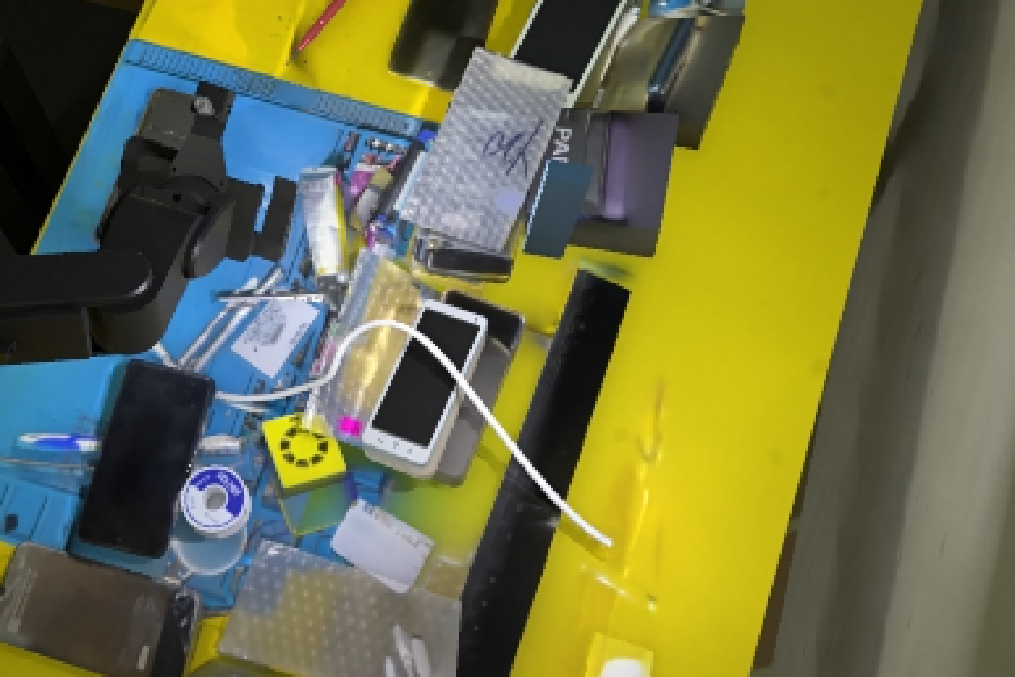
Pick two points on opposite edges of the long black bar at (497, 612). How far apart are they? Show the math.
Physical span ≈ 5.7 cm
Edges: (459, 599), (526, 622)
Span in pixels = √((526 − 459)² + (622 − 599)²) = 71 px
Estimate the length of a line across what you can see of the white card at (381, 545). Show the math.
Physical span ≈ 7.7 cm
Edges: (341, 522), (421, 568)
Span in pixels = √((421 − 341)² + (568 − 522)²) = 92 px
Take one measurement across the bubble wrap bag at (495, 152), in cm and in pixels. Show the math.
Physical span ≈ 9.4 cm
Edges: (439, 128), (536, 170)
Span in pixels = √((536 − 439)² + (170 − 128)²) = 106 px
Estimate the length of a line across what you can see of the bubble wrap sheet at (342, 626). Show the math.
Physical span ≈ 18.7 cm
Edges: (238, 594), (456, 662)
Span in pixels = √((456 − 238)² + (662 − 594)²) = 228 px
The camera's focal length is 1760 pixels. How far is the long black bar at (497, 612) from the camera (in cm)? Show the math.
Distance = focal length × physical span / span in pixels = 1760 × 5.7 / 71 = 141.3 cm
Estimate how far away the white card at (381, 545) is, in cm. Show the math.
Distance = focal length × physical span / span in pixels = 1760 × 7.7 / 92 = 147.3 cm
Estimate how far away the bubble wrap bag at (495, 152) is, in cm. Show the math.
Distance = focal length × physical span / span in pixels = 1760 × 9.4 / 106 = 156.1 cm
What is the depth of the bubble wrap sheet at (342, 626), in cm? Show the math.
Distance = focal length × physical span / span in pixels = 1760 × 18.7 / 228 = 144.4 cm
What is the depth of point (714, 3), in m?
1.592
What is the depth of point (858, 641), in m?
1.543
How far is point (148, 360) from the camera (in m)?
1.539
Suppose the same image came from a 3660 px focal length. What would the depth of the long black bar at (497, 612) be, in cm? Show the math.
Distance = focal length × physical span / span in pixels = 3660 × 5.7 / 71 = 293.8 cm
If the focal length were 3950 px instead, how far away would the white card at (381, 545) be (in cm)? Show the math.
Distance = focal length × physical span / span in pixels = 3950 × 7.7 / 92 = 330.6 cm
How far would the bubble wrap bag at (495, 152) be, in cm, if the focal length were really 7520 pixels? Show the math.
Distance = focal length × physical span / span in pixels = 7520 × 9.4 / 106 = 666.9 cm
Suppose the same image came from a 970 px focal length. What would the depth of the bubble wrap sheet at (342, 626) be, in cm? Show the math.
Distance = focal length × physical span / span in pixels = 970 × 18.7 / 228 = 79.6 cm
